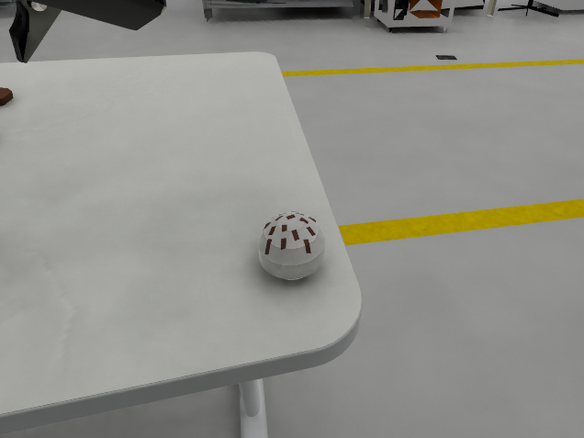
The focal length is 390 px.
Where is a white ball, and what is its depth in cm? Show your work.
Position in the image: (279, 253)
Edge pixels: (291, 211), (291, 279)
Size in the image = 279 - 211 = 68 px
Real size ≈ 4.7 cm
Distance = focal length * real size / size in the image = 390 * 4.7 / 68 = 27.0 cm
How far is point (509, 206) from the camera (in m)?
1.42
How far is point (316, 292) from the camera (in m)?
0.27
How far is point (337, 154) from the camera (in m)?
1.69
